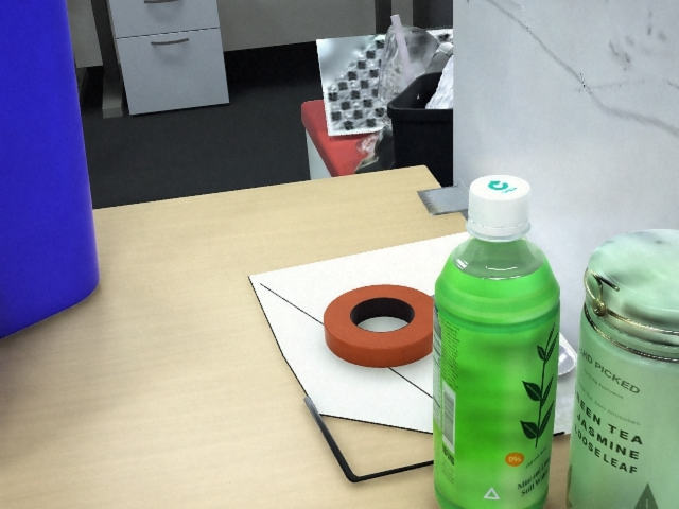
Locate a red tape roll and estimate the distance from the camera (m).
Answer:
(338, 338), 0.658 m

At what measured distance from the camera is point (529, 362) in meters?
0.448

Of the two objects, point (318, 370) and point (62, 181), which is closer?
point (318, 370)

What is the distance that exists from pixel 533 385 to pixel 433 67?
41.76 inches

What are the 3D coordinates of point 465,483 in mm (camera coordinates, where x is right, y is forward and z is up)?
(70, 491, -127)

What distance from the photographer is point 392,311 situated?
2.327 feet

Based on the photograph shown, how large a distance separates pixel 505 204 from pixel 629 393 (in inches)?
4.38

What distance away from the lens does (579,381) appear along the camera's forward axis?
1.528 feet

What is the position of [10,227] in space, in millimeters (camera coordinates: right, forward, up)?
(-255, 685, 21)

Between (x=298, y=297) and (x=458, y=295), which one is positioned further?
(x=298, y=297)

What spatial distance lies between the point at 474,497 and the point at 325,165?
114.9 cm

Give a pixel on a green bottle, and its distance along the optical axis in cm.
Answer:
[485, 410], 46.3 cm

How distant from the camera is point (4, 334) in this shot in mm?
717

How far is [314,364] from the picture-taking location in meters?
0.663

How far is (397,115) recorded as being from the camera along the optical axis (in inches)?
46.87

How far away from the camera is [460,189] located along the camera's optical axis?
913 mm

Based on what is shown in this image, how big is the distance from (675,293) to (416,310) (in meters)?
0.292

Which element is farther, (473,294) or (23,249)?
(23,249)

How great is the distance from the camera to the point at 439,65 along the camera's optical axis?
144.2cm
